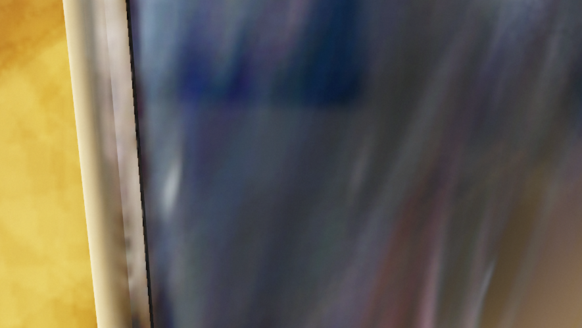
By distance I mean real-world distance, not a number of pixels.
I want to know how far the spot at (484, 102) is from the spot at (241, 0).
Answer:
~3.9 cm
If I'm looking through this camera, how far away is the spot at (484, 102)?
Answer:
~10.2 cm
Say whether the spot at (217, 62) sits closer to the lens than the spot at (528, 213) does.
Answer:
yes
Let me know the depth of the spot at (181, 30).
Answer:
~7.7 cm
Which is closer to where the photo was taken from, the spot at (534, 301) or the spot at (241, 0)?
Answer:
the spot at (241, 0)
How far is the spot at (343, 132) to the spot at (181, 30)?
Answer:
~2.4 cm
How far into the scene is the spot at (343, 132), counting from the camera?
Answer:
~9.2 cm
